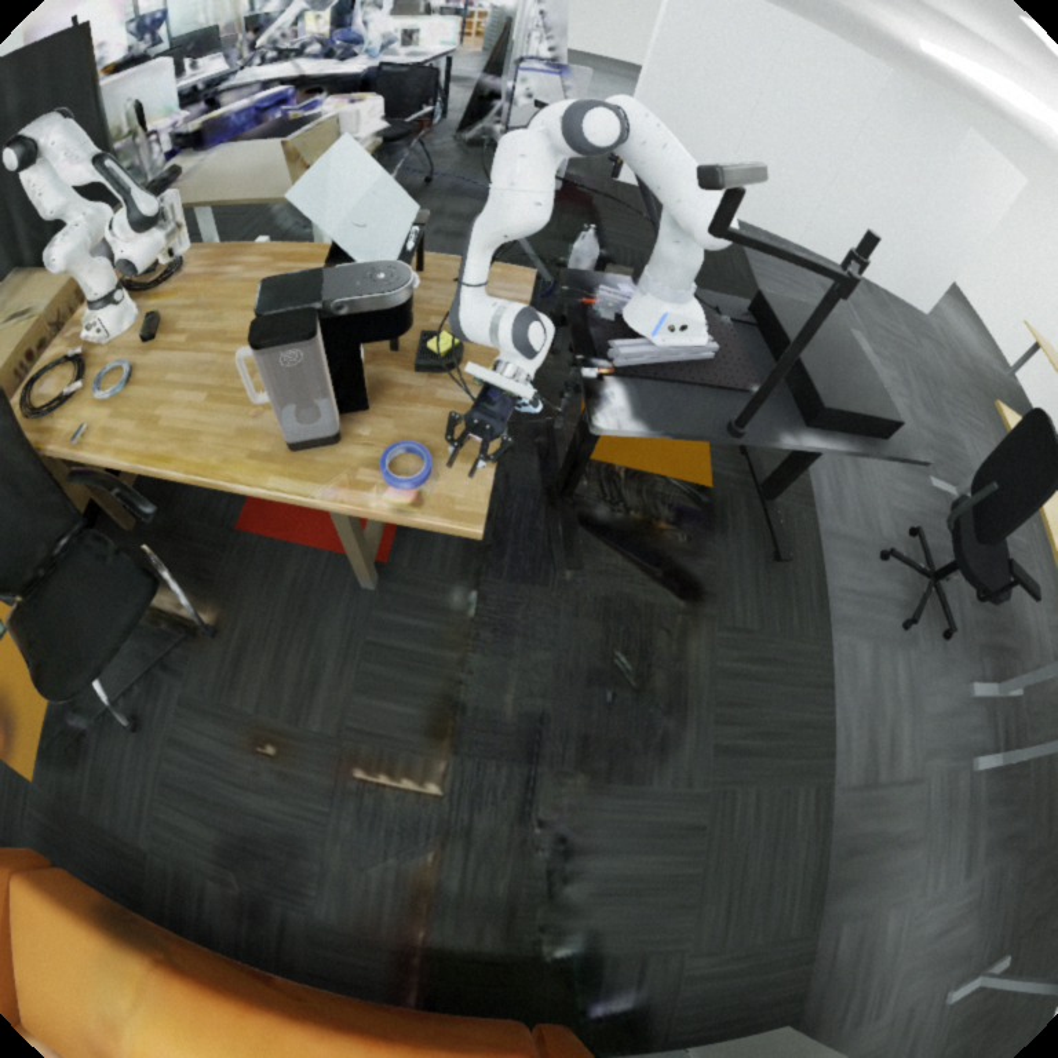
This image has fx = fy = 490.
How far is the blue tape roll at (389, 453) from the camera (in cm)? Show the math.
Physical span ~ 10.2 cm
Opposite edges: (380, 465), (431, 465)
Span in the image = 431 - 380 = 51 px
Depth = focal length * physical span / span in the image = 490 * 10.2 / 51 = 98.0 cm
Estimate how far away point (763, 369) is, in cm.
121.3
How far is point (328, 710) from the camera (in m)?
1.39
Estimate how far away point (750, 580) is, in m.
1.84
